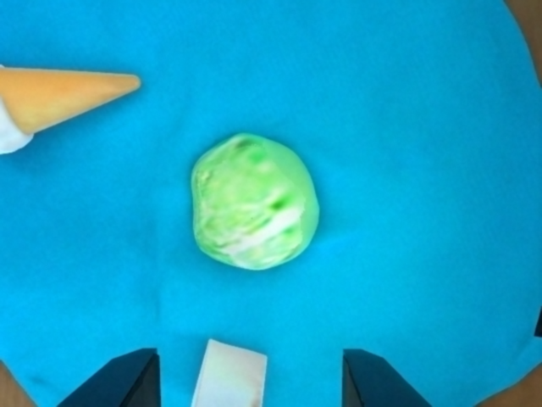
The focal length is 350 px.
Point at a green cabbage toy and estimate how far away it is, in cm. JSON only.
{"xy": [252, 214], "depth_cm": 13.7}
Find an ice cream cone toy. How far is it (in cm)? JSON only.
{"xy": [69, 96], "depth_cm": 14.4}
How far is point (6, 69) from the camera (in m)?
0.14
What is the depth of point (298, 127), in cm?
16.3
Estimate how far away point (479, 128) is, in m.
0.17
